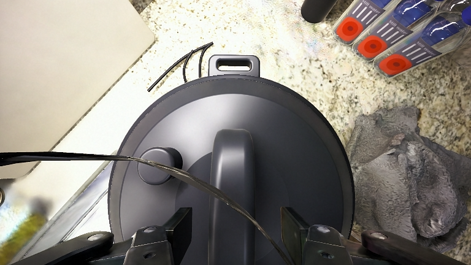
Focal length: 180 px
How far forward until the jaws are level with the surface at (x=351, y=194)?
It's 6.7cm.

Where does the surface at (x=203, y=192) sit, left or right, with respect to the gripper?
That's left.

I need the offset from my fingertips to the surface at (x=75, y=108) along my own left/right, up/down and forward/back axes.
Should be 34.3cm to the left, 14.1cm up and 24.7cm forward.

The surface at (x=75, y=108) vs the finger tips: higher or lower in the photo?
The surface at (x=75, y=108) is higher in the photo.

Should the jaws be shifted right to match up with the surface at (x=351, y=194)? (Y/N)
Y

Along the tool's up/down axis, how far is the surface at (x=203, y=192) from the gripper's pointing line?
Should be 1.1cm up.

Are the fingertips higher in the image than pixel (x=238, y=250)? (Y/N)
Y.

